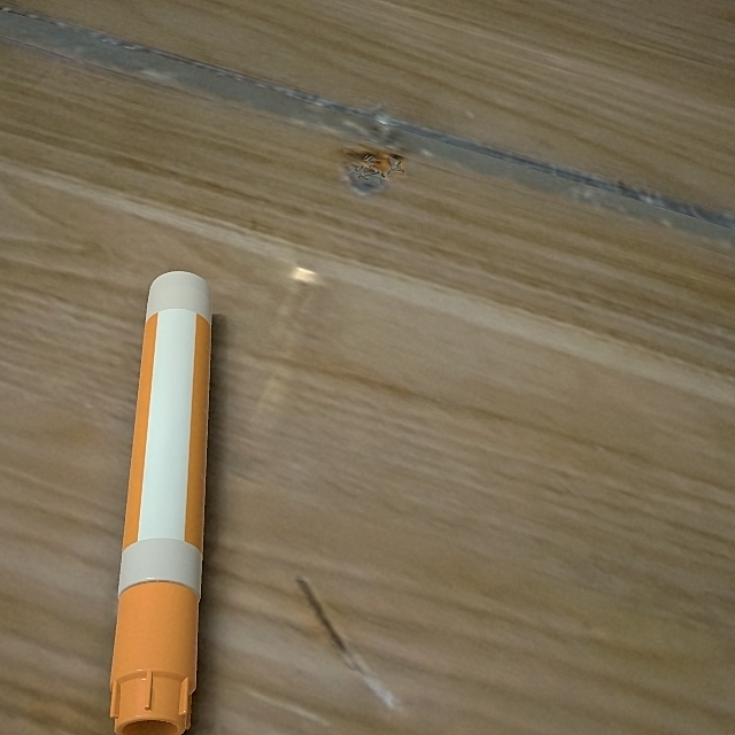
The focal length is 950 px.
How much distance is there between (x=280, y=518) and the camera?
0.240m

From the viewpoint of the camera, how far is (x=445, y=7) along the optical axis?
426mm

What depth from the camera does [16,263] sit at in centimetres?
28.4

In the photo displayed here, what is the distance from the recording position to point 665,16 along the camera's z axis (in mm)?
453

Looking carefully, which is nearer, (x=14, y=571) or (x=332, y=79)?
(x=14, y=571)

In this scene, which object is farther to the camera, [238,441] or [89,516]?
[238,441]

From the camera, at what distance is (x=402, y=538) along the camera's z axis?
242 millimetres

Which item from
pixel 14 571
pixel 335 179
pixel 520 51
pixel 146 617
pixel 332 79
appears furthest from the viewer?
pixel 520 51

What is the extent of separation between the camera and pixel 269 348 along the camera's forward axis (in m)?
0.277

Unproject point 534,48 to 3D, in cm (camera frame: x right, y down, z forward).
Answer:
(7.3, -13.9, 41.4)

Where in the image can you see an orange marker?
(165, 527)

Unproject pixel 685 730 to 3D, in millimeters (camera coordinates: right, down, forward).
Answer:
(73, 84, 219)

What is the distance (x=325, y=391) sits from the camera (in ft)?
0.885

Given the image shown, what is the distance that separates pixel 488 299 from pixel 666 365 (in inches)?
2.33

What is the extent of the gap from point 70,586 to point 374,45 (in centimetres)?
26.5

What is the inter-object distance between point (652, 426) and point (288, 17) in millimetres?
235

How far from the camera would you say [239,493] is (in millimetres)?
243

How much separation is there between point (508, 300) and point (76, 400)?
0.449ft
